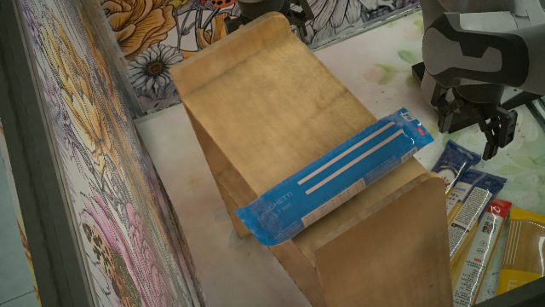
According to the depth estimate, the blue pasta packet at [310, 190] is 1.3 metres from the camera.
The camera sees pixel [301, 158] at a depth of 1.4 metres.
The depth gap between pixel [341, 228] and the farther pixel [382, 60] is 0.8 metres.
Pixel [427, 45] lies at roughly 1.3 metres from the camera.
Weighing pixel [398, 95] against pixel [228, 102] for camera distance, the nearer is pixel [228, 102].
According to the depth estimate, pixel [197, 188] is 1.9 metres from the camera.
